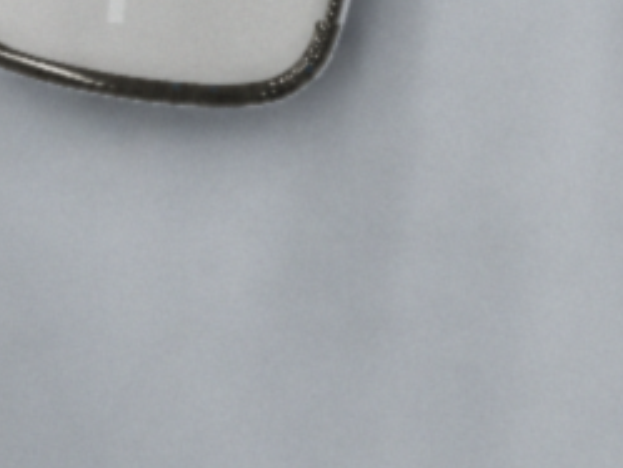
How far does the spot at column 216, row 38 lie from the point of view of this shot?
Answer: Maybe 12.9 cm.
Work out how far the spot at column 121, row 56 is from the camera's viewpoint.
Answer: I'd say 12.9 cm.
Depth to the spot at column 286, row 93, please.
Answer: I'd say 13.3 cm.
